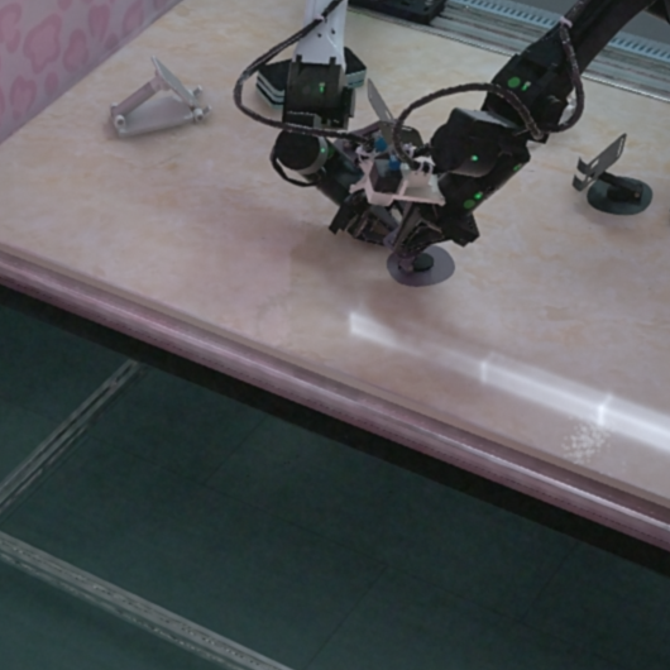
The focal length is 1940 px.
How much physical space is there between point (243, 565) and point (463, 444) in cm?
95.6

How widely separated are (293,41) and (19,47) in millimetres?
497

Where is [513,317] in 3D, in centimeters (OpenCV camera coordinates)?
(21.8, -2.1, 236.6)

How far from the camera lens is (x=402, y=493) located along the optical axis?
321.1cm

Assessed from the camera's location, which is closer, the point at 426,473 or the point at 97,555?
the point at 426,473

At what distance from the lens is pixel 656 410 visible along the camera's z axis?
2.231 m

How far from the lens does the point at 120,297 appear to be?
96.62 inches

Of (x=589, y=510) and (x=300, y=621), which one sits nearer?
(x=589, y=510)

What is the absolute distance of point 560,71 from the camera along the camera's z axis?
2.267 metres

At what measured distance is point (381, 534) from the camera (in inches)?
123.74

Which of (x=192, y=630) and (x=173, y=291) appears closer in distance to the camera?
(x=173, y=291)

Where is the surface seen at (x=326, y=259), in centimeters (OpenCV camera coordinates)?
(-1.0, -9.6, 246.8)

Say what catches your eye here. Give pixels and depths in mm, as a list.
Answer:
- white phone stand (140, 113): 2722 mm

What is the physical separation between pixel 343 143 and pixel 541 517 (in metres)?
0.684

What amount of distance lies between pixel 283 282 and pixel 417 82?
18.92 inches

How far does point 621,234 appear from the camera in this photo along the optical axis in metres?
2.483

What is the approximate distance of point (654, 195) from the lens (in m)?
2.544

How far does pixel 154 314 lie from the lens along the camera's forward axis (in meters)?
2.426
